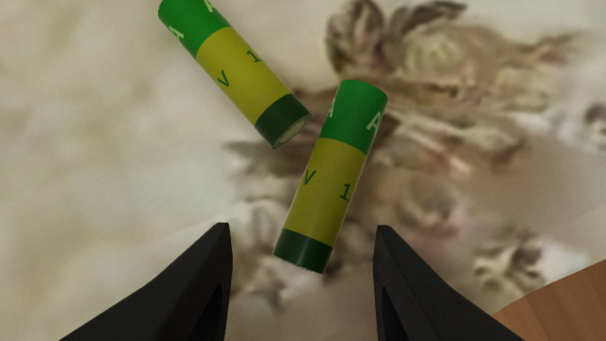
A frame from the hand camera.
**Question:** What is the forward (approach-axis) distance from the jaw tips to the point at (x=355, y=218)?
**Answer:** 0.011m

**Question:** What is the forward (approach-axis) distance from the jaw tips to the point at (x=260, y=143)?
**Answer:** 0.025m

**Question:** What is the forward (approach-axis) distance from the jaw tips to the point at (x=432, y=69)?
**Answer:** 0.042m

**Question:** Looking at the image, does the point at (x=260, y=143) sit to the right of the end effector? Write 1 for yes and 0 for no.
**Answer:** 0

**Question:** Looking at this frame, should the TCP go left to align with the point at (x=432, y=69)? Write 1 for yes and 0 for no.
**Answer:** 0

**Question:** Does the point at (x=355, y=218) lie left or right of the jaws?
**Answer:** right

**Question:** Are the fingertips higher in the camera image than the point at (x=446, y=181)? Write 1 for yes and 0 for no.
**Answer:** 0

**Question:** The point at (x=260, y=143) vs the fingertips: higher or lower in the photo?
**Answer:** higher

